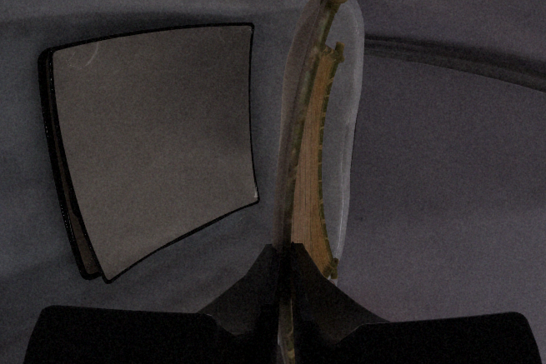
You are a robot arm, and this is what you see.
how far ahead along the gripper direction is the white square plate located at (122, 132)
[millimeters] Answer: 168 mm.
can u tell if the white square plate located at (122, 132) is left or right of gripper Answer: Left.
